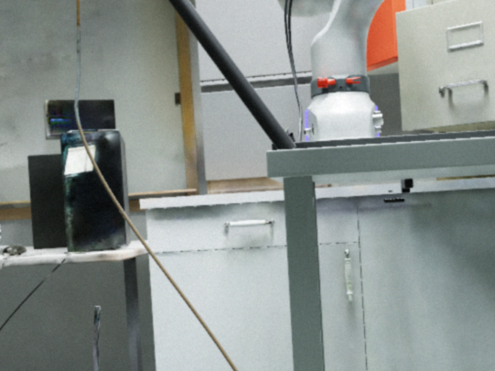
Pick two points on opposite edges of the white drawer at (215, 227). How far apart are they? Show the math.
Real size ≈ 12.5 cm
Edge pixels: (214, 205), (217, 249)
Size in pixels = √((217 - 214)² + (249 - 205)²) = 44 px
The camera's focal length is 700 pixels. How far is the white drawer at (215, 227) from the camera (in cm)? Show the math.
Distance from the camera = focal length × real size / size in pixels = 700 × 12.5 / 44 = 198.9 cm
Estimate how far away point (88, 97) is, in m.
2.979
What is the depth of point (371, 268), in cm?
195.9
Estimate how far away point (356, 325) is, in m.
1.967
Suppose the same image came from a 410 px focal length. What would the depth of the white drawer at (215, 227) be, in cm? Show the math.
Distance from the camera = focal length × real size / size in pixels = 410 × 12.5 / 44 = 116.5 cm
